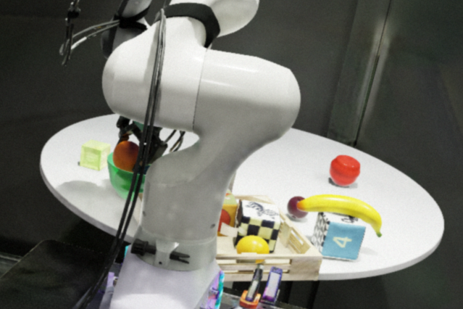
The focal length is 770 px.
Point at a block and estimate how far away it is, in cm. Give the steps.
Pixel: (343, 230)
Endpoints: (313, 230), (362, 241)
Size in pixels = √((362 - 313)² + (241 - 230)²) = 50 px
Real size ≈ 10.4 cm
Depth = focal length · real size / size in pixels = 770 · 10.4 / 50 = 160.2 cm
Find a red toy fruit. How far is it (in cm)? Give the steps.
Pixel: (338, 172)
Endpoints: (328, 170), (360, 170)
Size in pixels = 360 - 328 = 32 px
Real size ≈ 7.6 cm
Depth = focal length · real size / size in pixels = 770 · 7.6 / 32 = 182.9 cm
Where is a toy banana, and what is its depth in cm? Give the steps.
Pixel: (326, 202)
Endpoints: (308, 197), (381, 222)
Size in pixels = √((381 - 308)² + (222 - 197)²) = 77 px
Real size ≈ 15.7 cm
Depth = focal length · real size / size in pixels = 770 · 15.7 / 77 = 157.0 cm
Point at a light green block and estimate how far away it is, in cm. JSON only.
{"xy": [98, 157], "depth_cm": 185.6}
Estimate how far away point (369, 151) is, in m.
2.397
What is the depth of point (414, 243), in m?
1.709
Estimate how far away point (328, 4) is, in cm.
230.0
